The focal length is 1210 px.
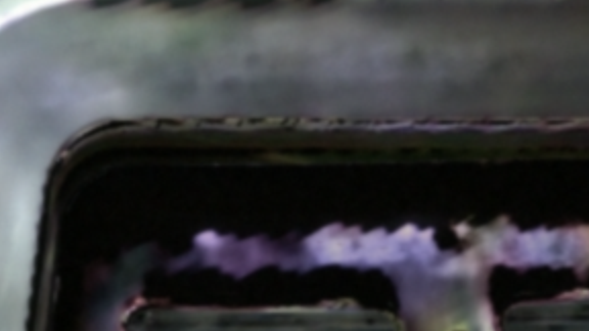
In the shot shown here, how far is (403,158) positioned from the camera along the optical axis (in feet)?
0.634

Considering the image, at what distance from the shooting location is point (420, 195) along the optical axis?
186mm

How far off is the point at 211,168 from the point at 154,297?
23 mm

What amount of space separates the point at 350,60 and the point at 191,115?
26 mm

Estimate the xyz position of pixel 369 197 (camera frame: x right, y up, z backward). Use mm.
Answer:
(11, -5, -186)

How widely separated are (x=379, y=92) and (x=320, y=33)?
1.3 cm

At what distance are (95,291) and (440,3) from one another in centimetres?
6.9

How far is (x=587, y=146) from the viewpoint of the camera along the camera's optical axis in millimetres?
191

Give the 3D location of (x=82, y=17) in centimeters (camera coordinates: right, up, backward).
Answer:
(-3.3, 2.3, -18.9)

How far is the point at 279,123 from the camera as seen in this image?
183 millimetres

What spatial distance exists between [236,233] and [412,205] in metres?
0.027

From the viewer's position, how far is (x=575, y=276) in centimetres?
17.9

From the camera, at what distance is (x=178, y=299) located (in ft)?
0.582

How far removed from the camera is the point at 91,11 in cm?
18.9

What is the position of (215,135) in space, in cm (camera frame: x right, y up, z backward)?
(-1.2, 0.5, -18.8)

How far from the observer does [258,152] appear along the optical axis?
7.55 inches

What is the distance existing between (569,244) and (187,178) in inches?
2.32

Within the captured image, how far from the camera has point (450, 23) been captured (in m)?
0.189
